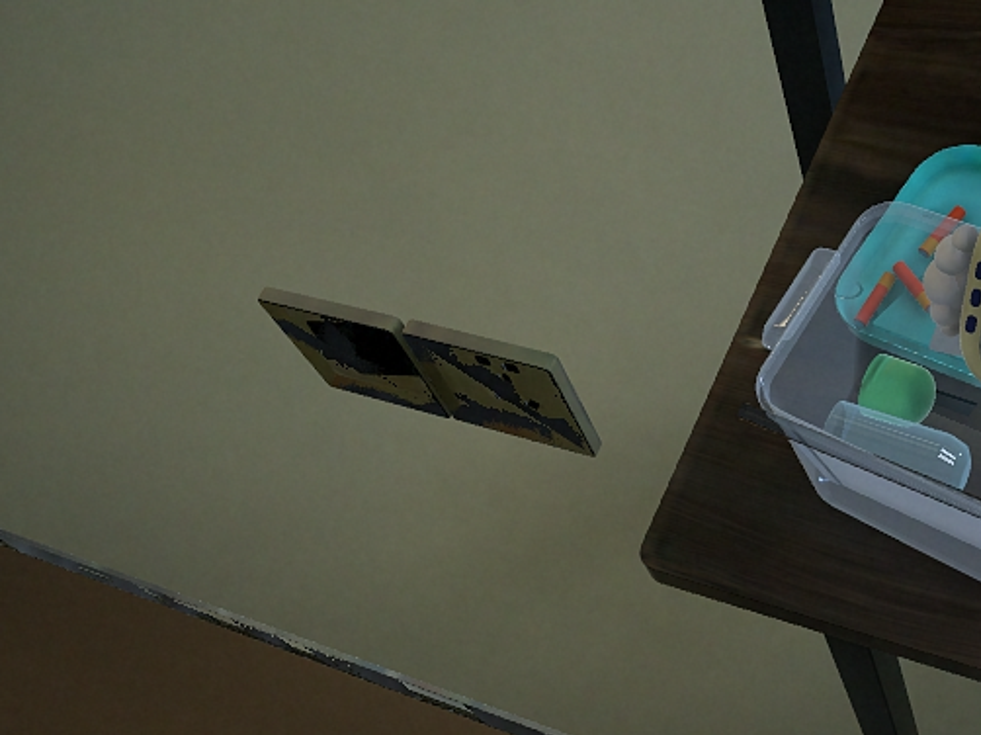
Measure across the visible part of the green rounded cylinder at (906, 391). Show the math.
Actual size ≈ 4.6 cm
Edge pixels: (863, 376), (933, 400)
Apparent size = √((933 − 863)² + (400 − 376)²) = 74 px
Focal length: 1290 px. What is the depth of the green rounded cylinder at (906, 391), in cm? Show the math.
Distance = focal length × actual size / apparent size = 1290 × 4.6 / 74 = 80.2 cm
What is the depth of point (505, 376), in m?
0.62
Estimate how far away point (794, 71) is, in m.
1.17
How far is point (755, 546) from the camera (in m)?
0.83
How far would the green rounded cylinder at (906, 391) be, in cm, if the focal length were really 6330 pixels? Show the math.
Distance = focal length × actual size / apparent size = 6330 × 4.6 / 74 = 393.5 cm
